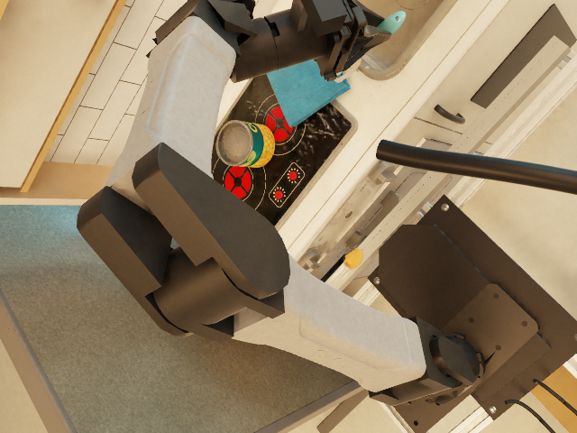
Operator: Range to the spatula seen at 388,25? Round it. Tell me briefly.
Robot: Looks like 67 centimeters.
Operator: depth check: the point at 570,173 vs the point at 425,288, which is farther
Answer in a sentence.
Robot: The point at 425,288 is deeper.
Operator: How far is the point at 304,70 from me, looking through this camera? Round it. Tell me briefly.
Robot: Close to 80 centimeters.
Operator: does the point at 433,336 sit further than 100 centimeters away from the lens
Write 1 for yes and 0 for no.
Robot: 0
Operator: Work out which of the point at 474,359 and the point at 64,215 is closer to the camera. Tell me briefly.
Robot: The point at 474,359, by the look of it.
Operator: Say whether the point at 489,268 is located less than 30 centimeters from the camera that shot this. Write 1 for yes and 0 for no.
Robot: 0
